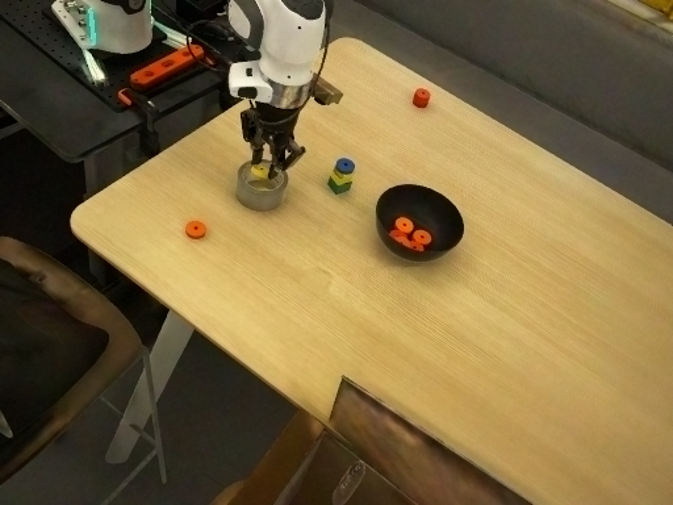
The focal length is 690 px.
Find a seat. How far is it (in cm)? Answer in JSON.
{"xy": [42, 433], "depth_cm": 119.2}
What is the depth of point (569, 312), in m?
1.303
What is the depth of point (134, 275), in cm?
114.0
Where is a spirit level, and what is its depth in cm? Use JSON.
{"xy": [151, 71], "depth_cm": 142.8}
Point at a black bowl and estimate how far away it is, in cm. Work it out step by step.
Pixel: (393, 204)
Endpoints: (385, 190), (448, 253)
Size in pixels = sqrt((448 - 385)^2 + (253 - 190)^2) = 89 px
Physical size: about 17.4 cm
Distance from the camera = focal length * physical size / size in pixels = 690 * 17.4 / 89 = 134.9 cm
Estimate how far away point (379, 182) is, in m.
1.416
